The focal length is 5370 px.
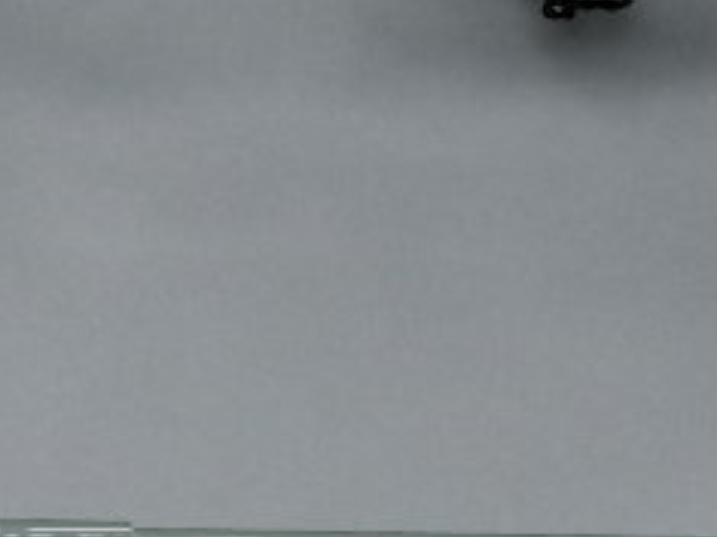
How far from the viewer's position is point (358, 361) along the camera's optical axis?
118.0cm

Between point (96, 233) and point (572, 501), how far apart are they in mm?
140

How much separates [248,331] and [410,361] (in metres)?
0.037

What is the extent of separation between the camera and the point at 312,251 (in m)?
1.212

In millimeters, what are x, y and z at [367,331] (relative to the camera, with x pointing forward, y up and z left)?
(1189, -14, -2)

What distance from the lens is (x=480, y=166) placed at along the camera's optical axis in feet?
4.073

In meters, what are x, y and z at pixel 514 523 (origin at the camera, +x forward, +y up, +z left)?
(1.136, -0.054, -0.033)

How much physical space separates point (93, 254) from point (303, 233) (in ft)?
0.159

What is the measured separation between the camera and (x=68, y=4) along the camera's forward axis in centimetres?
128.9

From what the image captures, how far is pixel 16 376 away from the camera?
117.1 cm

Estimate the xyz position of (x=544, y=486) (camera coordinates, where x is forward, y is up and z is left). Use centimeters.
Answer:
(114.7, -4.7, -4.0)

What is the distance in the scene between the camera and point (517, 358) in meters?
1.183

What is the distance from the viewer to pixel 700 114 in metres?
1.262

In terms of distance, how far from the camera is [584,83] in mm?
1271

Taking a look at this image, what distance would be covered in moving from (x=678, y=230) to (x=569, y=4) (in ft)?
0.272

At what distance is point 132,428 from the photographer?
1.157m
